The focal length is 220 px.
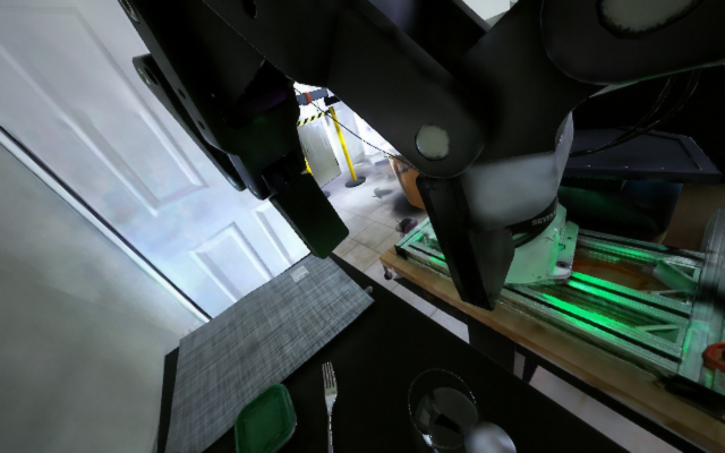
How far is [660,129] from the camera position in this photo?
49.5cm

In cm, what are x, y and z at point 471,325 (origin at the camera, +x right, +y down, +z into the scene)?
(23.8, 21.6, 48.8)

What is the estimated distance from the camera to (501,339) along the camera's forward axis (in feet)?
1.449

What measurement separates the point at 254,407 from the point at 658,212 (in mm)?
792

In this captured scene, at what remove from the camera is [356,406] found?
359mm

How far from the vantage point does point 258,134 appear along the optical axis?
0.080 meters

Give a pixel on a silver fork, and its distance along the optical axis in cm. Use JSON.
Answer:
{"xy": [330, 402], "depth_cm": 37.1}

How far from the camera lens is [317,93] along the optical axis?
64.0 cm

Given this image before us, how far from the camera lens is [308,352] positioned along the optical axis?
0.447 m

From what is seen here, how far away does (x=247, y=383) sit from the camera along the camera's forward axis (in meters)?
0.438

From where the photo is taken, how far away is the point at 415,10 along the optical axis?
0.122 feet

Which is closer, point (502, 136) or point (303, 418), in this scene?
point (502, 136)

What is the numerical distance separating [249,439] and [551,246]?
55.6 cm

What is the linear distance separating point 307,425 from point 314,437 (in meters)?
0.022

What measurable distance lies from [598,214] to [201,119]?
64.0 cm

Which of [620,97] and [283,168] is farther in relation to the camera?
[620,97]

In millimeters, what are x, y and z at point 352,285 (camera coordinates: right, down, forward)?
(-24, 148, 558)

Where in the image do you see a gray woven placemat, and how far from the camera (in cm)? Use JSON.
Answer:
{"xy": [329, 298], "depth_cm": 54.9}

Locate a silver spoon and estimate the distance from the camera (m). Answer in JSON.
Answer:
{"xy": [487, 443], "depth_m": 0.181}

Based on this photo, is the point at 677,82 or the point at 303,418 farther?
the point at 677,82
